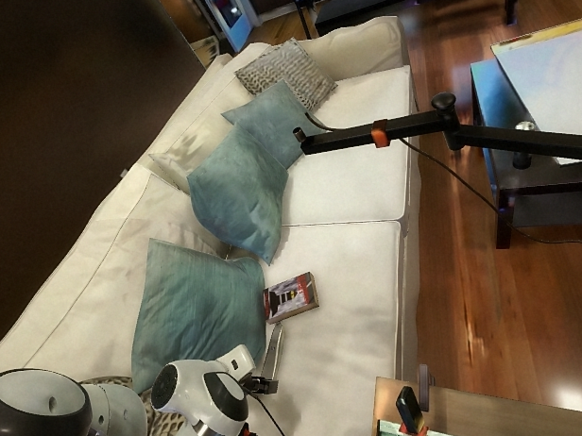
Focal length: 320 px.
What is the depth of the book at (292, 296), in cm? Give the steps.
Actual span ≈ 17.7 cm
Edges: (263, 307), (315, 288)
Apparent span = √((315 − 263)² + (307 − 288)²) = 55 px
Depth = focal length × actual span ÷ apparent span = 320 × 17.7 ÷ 55 = 103.0 cm
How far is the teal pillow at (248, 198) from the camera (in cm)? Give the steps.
Actual span ≈ 36.1 cm
Edges: (204, 159), (281, 228)
Apparent span = √((281 − 204)² + (228 − 159)²) = 103 px
Depth = focal length × actual span ÷ apparent span = 320 × 36.1 ÷ 103 = 112.2 cm
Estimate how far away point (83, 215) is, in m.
2.089
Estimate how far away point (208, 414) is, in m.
0.540
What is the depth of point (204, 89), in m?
1.496
